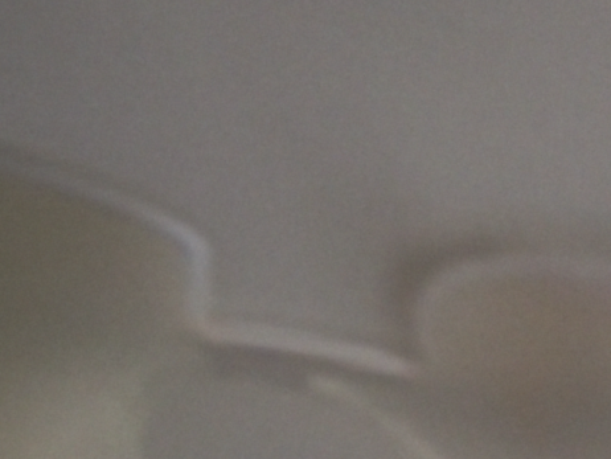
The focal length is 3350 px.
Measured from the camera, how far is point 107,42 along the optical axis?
59.4 cm

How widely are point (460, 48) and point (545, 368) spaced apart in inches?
2.44

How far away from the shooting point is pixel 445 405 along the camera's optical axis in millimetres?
600

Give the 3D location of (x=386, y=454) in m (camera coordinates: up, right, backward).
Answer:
(-0.041, 0.015, -0.612)

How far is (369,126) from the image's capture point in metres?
0.578

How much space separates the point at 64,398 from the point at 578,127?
0.426 ft

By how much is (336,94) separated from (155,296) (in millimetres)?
62

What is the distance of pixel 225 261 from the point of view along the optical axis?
1.988ft

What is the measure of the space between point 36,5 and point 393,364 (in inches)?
3.55

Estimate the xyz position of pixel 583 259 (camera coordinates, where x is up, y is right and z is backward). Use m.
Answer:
(-0.005, 0.048, -0.573)

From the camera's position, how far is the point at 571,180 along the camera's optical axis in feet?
1.857

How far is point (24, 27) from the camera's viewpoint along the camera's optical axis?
60.0 cm

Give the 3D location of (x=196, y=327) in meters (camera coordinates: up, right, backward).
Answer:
(-0.018, -0.020, -0.616)

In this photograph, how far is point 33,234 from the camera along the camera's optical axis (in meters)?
0.622

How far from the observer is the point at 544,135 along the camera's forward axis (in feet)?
1.851

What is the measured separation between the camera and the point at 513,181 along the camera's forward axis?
1.874 feet
